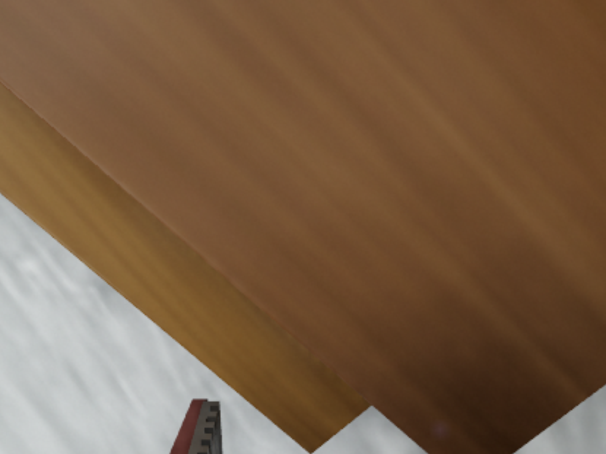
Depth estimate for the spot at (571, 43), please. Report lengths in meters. 0.086 m
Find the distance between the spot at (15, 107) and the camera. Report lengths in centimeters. 11.6 cm
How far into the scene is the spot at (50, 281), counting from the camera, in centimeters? 15.6 cm
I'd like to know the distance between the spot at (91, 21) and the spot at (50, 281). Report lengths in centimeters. 8.9 cm
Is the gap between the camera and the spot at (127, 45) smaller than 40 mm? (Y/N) N
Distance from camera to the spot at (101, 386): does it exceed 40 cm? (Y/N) N
